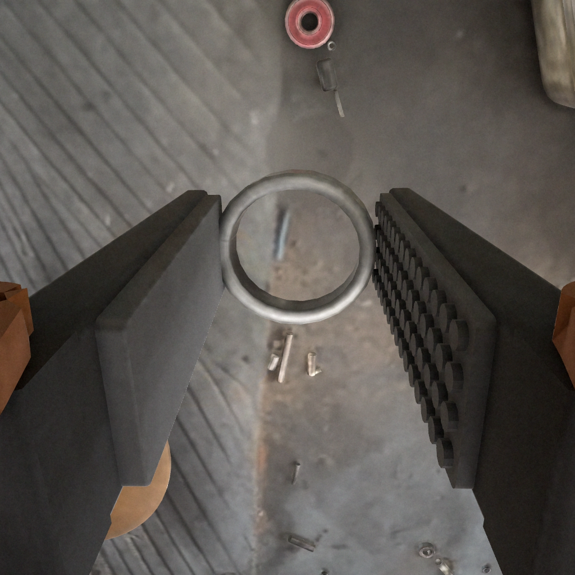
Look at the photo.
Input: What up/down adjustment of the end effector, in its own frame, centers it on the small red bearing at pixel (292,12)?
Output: 2.3 in up
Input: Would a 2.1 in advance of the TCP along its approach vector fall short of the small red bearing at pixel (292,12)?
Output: yep
